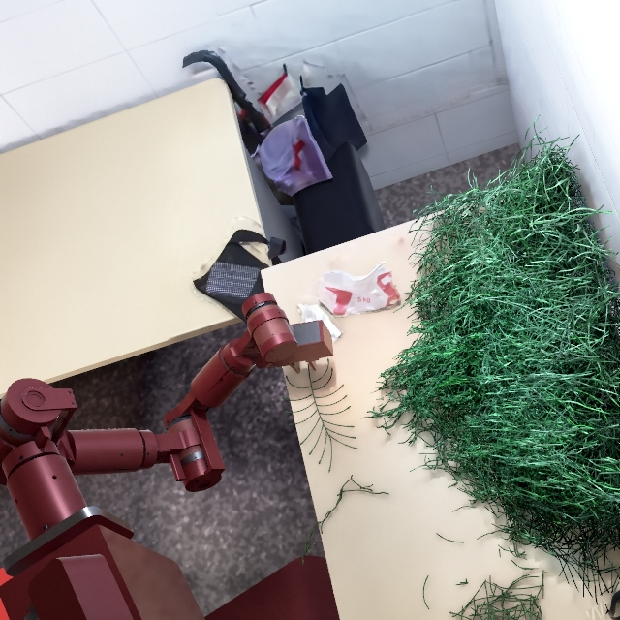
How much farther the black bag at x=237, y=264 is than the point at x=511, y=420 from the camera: 47 cm.
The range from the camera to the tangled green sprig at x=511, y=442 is 172 cm.
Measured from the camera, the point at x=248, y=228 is 231 cm away.
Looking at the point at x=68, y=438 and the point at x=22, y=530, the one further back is the point at x=22, y=530.
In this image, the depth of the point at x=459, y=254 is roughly 204 cm.
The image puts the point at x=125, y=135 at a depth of 249 cm.
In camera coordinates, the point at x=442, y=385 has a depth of 185 cm.
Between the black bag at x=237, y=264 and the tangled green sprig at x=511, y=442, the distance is 76 cm.
